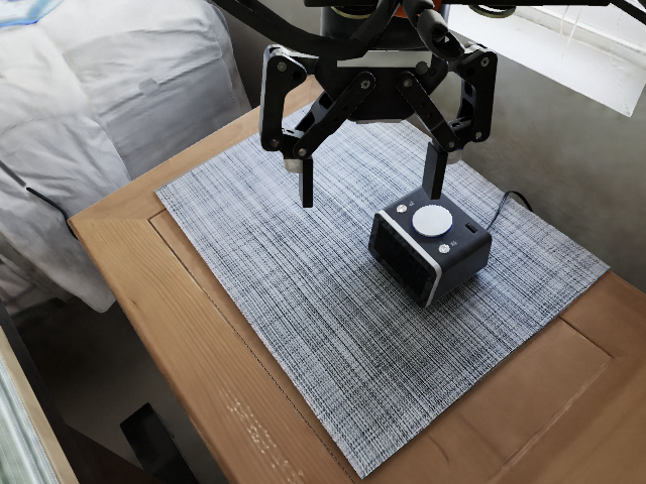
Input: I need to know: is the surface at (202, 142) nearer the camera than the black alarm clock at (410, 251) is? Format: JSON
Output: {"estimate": false}
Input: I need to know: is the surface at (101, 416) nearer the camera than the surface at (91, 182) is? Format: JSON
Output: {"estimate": false}
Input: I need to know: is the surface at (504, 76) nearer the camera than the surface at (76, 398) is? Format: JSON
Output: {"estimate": true}
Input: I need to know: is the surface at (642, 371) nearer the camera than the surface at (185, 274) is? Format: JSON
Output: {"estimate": true}
